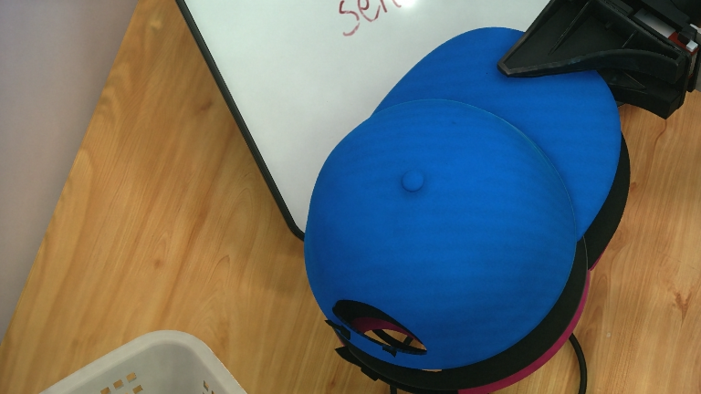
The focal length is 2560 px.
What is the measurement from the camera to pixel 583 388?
1.874m

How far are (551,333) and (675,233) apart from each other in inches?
11.23

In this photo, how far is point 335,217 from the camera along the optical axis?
1636 millimetres

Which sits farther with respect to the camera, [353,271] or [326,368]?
[326,368]

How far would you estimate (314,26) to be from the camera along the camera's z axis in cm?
194.6

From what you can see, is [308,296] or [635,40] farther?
[308,296]

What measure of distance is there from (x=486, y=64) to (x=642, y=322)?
280 millimetres

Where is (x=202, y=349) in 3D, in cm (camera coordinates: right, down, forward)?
(-10.5, 10.8, 181.5)

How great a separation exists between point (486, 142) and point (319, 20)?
1.149 feet

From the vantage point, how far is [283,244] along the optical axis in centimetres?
198.7

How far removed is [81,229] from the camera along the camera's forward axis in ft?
6.630

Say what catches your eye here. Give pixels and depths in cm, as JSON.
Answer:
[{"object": "black wire hat stand", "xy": [577, 347], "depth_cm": 189.4}, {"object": "blue hat", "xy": [443, 164], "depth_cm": 161.5}]

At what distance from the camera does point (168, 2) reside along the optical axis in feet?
7.018

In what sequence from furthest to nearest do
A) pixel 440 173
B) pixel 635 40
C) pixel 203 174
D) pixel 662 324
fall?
pixel 203 174 → pixel 662 324 → pixel 635 40 → pixel 440 173

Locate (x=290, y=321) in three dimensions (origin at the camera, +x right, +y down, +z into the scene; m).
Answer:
(-0.045, 0.095, 1.946)

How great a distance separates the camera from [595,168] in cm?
170.4

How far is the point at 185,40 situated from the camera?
83.22 inches

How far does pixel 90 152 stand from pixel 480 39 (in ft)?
1.433
